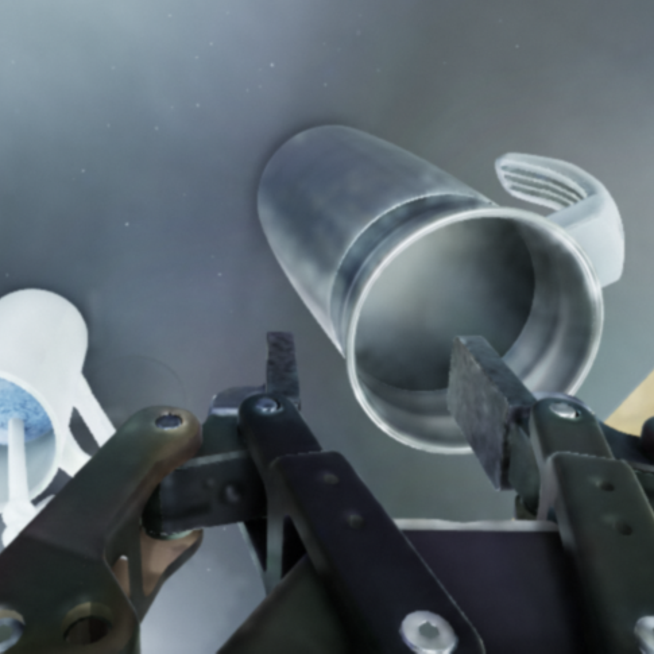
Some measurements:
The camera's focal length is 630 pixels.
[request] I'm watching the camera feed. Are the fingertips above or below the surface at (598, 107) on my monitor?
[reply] below
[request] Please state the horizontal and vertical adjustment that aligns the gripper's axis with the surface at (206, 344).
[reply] left: 6.5cm, then down: 10.8cm
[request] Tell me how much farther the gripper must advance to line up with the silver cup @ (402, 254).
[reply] 20.9cm
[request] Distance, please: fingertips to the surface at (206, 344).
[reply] 28.1cm
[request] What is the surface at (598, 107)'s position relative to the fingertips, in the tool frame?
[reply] right: 19.4cm, then up: 5.2cm, then forward: 27.6cm
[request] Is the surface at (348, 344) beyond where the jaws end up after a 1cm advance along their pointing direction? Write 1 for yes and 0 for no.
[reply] 1
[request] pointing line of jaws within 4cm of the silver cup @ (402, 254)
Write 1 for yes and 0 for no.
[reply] 0
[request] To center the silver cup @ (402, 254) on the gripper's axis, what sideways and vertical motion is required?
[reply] right: 5.7cm, then down: 3.0cm
